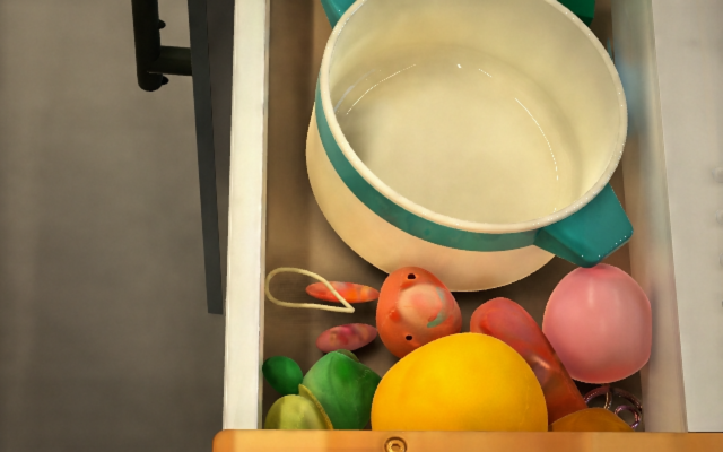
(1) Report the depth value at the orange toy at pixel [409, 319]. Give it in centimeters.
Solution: 91.5
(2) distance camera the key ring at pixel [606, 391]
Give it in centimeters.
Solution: 94.2
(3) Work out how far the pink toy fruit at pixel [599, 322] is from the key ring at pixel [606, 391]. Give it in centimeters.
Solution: 4.3
